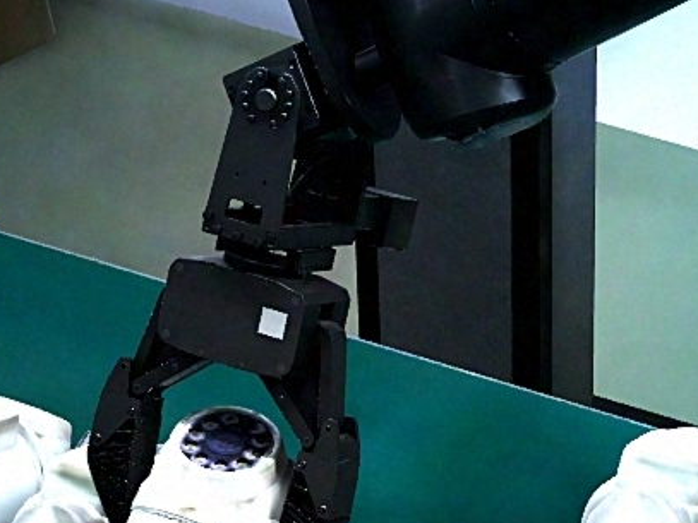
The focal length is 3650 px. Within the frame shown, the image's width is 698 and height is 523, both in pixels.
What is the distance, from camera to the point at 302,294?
1822mm

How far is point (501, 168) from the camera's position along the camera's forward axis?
2443 mm

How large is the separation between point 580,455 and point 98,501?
1.105 feet

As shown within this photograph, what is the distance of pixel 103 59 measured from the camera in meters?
3.83

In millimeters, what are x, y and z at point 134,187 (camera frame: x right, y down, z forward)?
(-214, -74, 3642)

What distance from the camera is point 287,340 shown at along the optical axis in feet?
5.99

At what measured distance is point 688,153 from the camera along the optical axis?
3657 mm

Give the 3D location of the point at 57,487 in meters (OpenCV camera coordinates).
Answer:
(-0.159, 0.123, 1.985)

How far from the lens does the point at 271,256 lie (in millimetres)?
1865

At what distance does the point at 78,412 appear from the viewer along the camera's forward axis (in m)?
2.22

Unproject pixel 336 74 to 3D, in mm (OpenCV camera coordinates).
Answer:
(-6, -92, 1800)

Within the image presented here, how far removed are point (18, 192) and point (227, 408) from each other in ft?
5.85

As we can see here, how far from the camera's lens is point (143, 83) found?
379.3cm

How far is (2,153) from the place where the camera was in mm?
3699
